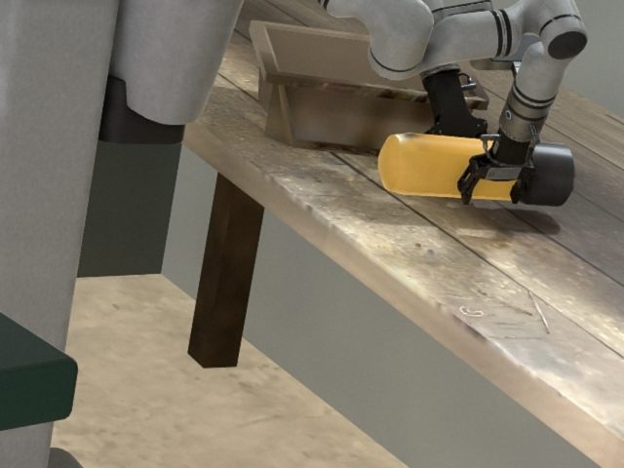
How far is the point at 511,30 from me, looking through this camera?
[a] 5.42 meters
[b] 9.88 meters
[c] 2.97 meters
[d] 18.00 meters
c
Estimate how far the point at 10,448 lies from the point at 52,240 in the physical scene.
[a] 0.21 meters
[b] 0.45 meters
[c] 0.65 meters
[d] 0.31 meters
d
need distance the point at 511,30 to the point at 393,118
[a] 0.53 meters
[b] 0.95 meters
a
